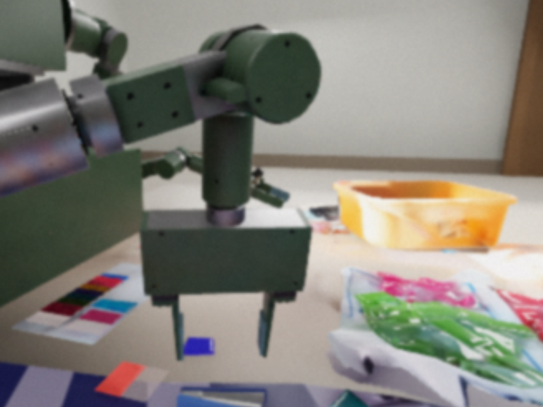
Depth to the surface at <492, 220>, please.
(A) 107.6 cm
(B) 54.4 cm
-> A
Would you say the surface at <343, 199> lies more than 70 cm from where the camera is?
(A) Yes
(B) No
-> A
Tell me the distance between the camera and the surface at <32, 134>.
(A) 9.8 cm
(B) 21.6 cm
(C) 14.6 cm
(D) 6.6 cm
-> B
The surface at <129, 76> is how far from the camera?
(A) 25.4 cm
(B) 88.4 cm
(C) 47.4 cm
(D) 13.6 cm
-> A
